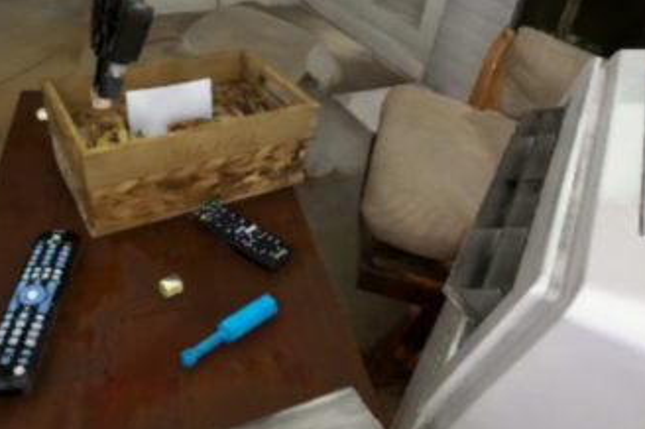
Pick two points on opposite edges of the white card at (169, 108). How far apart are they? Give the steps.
Real size: about 12.7 cm
Opposite edges: (127, 115), (211, 102)
Size in the image = sqrt((211 - 127)^2 + (115 - 102)^2) = 85 px
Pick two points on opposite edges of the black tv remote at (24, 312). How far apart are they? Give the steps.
Real size: about 5.1 cm
Opposite edges: (6, 304), (55, 326)
Size in the image = sqrt((55 - 6)^2 + (326 - 304)^2) = 54 px
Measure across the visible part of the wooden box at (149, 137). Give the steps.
Real size: about 32.6 cm
Opposite edges: (57, 160), (310, 97)
Size in the image = sqrt((310 - 57)^2 + (160 - 97)^2) = 261 px
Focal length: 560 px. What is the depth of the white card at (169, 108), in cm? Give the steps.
Depth = focal length * real size / size in the image = 560 * 12.7 / 85 = 83.7 cm
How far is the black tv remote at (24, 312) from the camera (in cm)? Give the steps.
Depth = focal length * real size / size in the image = 560 * 5.1 / 54 = 52.9 cm
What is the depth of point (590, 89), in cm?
55.7
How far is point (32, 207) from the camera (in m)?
0.69
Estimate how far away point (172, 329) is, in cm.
55.9
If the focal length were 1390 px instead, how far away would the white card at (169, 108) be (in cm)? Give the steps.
Depth = focal length * real size / size in the image = 1390 * 12.7 / 85 = 207.7 cm
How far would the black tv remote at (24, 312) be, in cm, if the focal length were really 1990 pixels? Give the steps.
Depth = focal length * real size / size in the image = 1990 * 5.1 / 54 = 187.9 cm
